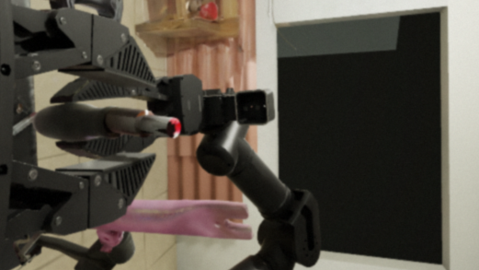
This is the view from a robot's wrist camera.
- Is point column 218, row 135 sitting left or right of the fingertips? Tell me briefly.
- Going by the photo, right.
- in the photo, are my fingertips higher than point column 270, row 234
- Yes.
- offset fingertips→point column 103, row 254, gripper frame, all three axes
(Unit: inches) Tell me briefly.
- Point column 103, row 254 is 2.0 inches left, 4.7 inches down and 1.7 inches forward.
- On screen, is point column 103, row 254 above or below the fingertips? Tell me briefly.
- Point column 103, row 254 appears below the fingertips in the camera image.
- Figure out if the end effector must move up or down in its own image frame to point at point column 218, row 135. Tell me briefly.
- Nudge it down.
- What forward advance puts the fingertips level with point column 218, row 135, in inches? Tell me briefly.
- About 11.2 inches, forward only.
